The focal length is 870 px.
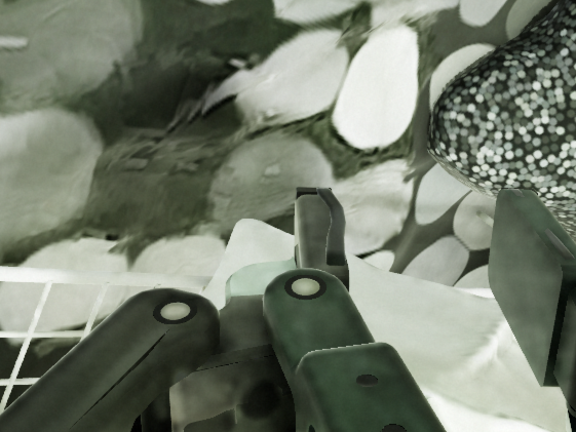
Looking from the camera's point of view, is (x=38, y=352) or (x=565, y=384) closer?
(x=565, y=384)

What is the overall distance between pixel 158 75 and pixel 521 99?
0.884 ft

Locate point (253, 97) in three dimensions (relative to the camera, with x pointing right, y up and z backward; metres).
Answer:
(-0.022, 0.076, -0.558)

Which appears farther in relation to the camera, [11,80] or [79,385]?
[11,80]

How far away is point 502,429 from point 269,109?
33.3 cm

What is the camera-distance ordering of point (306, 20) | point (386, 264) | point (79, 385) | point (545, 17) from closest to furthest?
point (79, 385) → point (306, 20) → point (545, 17) → point (386, 264)

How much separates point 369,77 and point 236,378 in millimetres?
500

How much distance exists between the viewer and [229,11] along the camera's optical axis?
1.675ft

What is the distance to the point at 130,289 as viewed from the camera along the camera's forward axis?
0.610m

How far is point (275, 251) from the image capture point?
0.426 metres

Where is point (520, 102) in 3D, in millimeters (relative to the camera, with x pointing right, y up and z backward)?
(167, 82, -625)

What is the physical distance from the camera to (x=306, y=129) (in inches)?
23.77

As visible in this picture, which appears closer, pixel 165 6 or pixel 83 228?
pixel 165 6

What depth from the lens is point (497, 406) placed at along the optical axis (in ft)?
0.958

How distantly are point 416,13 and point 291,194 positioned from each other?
6.14 inches

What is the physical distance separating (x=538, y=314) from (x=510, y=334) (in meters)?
0.254

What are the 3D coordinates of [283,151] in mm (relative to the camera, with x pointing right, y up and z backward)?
(-3, 45, -608)

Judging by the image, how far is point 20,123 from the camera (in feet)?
1.578

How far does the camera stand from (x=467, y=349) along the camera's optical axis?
34.0 cm

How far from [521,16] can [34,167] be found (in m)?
0.375

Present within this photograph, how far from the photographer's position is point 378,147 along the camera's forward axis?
0.632 m

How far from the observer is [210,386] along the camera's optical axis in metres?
0.119

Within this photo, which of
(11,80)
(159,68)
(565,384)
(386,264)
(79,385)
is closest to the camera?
(79,385)
